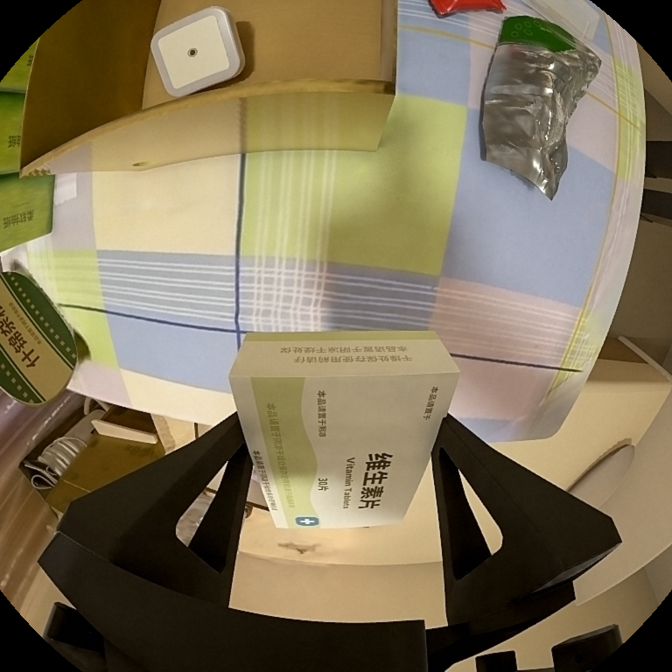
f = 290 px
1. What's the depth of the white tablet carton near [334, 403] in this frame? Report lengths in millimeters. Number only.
86
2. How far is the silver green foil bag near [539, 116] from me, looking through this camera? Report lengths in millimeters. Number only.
122
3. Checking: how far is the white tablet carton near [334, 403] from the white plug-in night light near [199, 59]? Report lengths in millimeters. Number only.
239
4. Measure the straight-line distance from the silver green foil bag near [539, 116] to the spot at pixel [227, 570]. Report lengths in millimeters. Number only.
291
